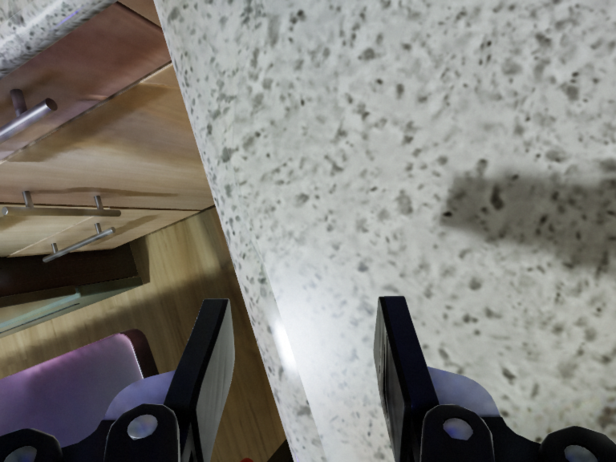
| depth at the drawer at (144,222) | 105.5 cm |
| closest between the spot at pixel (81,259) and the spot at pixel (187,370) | the spot at pixel (187,370) |
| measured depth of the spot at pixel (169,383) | 9.7 cm |
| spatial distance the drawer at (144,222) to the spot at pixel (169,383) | 102.1 cm |
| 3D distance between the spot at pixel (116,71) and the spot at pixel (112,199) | 42.7 cm |
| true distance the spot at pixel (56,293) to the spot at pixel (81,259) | 12.7 cm |
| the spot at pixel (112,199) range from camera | 81.2 cm |
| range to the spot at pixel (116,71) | 43.0 cm |
